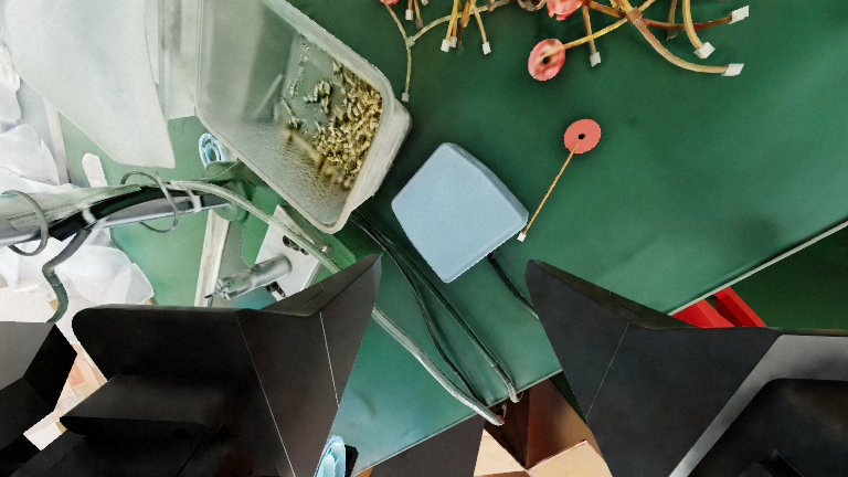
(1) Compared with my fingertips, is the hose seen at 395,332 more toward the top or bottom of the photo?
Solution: bottom
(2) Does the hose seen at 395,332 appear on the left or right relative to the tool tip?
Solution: left
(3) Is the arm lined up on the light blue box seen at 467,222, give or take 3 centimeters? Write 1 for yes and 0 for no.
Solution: 1
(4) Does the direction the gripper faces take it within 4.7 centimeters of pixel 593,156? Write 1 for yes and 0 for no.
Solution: 0
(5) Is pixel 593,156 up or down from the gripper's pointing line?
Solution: up
